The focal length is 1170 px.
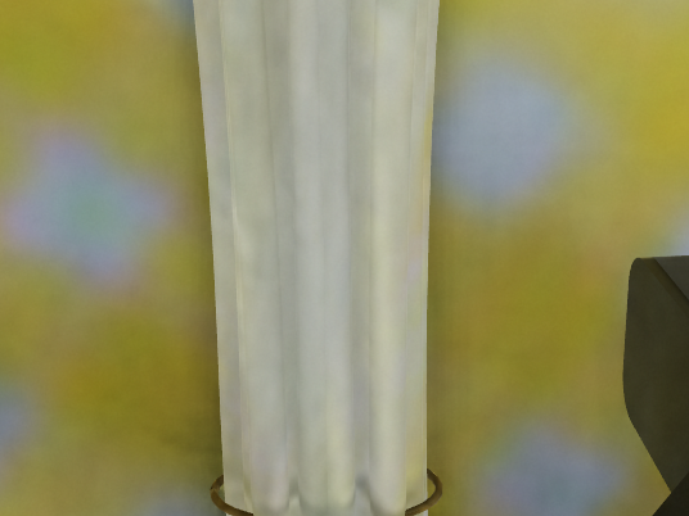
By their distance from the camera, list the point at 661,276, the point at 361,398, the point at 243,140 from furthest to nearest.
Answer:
1. the point at 361,398
2. the point at 243,140
3. the point at 661,276

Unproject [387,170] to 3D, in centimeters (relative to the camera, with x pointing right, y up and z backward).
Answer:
(0.7, 1.4, -18.5)

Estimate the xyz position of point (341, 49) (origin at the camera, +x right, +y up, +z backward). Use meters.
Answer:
(-0.001, 0.032, -0.179)

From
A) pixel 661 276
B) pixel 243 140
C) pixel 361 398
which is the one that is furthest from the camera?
pixel 361 398

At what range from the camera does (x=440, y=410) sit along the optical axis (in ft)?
0.75

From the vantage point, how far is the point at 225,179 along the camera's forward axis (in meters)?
0.20

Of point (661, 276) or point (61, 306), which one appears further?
point (61, 306)

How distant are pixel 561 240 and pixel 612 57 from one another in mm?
34

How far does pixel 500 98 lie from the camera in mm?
207

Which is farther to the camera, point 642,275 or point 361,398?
point 361,398

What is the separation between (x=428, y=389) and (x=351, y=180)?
5.3 cm

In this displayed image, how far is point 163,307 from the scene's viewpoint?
0.714ft

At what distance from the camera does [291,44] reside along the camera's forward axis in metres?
0.18

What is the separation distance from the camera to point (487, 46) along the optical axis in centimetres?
20.4

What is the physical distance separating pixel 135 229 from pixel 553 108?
0.255 ft

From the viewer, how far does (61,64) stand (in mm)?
200

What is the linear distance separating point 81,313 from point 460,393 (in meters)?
0.07

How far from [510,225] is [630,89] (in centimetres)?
3.2

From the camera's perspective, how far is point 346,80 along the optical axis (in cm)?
18.1

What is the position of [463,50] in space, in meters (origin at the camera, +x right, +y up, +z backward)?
(0.020, 0.036, -0.204)

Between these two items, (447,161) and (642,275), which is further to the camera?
(447,161)

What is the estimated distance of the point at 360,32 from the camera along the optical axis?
0.18m

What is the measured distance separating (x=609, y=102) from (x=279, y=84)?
0.201 feet
